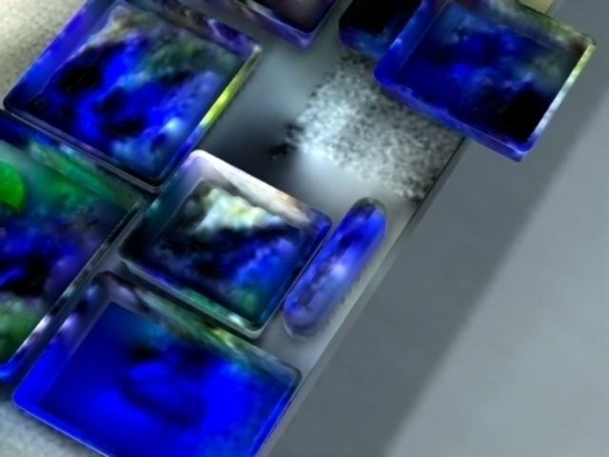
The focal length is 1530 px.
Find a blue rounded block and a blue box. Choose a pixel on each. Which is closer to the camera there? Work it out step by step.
Blue rounded block: pixel (368, 213), depth: about 90.4 cm
Blue box: pixel (513, 10), depth: about 100.1 cm
Comparison: 90.4 < 100.1
Answer: blue rounded block
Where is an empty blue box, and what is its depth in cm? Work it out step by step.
Pixel: (226, 401)
Edge pixels: (54, 335), (262, 443)
Size in pixels = sqrt((262 - 54)^2 + (443 - 335)^2) = 234 px
True size: about 13.6 cm
Distance = focal length * true size / size in pixels = 1530 * 13.6 / 234 = 88.9 cm
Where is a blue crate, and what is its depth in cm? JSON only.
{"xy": [79, 166], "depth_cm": 93.6}
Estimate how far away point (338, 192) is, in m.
0.951
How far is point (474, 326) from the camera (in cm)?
174.1
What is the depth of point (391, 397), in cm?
169.5
